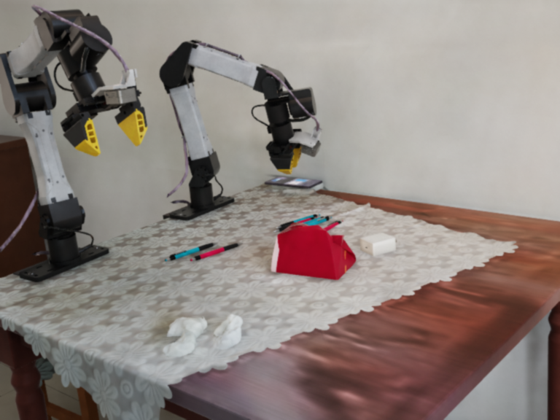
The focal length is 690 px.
Which one's further back, the smaller crumpled white tissue at pixel 228,327 or the spot at pixel 210,157?
the spot at pixel 210,157

Which one is less deep in the scene, the black phone at pixel 278,181 or the red packet at pixel 318,252?
the red packet

From where this photo was taken, how far away is the larger crumpled white tissue at pixel 177,348, in metres?
1.09 metres

Compared with the spot at pixel 462,286, is the spot at pixel 429,71 closer to the camera? Answer yes or no.
no

I want the one farther from the camera, the spot at pixel 380,120 or the spot at pixel 105,261.
the spot at pixel 380,120

I'd like to know the distance between the smaller crumpled white tissue at pixel 228,327 and the larger crumpled white tissue at pixel 177,348. I need it in metres.
0.09 metres

